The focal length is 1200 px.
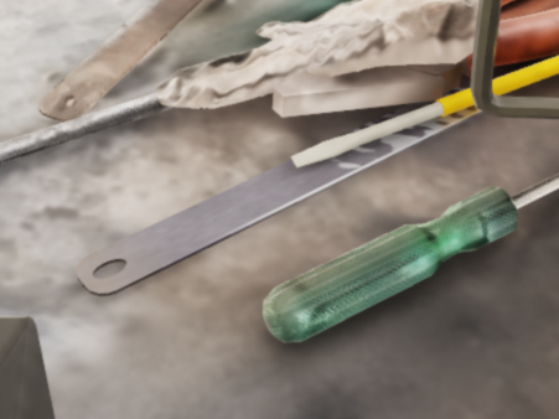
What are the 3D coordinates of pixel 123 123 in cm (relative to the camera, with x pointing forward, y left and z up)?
(48.6, 6.3, 3.5)

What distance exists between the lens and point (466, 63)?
49.9 centimetres

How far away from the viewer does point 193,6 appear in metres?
0.551

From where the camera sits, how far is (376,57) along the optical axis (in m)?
0.474

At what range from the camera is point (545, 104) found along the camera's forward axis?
186mm

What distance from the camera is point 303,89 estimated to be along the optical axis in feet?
1.543

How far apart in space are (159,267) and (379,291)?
0.265ft

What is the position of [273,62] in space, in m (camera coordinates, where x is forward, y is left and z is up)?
(0.489, 0.003, 0.060)

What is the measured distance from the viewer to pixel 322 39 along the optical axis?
19.47 inches

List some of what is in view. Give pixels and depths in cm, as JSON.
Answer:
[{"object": "crumpled rag", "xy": [389, 40], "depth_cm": 47.7}, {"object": "grey metal saw blade", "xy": [192, 221], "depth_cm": 44.8}, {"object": "long screwdriver", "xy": [329, 286], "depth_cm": 40.0}]

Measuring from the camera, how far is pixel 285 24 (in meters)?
0.525

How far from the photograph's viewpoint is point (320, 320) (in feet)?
1.307

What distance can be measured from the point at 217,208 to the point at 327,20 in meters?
0.117
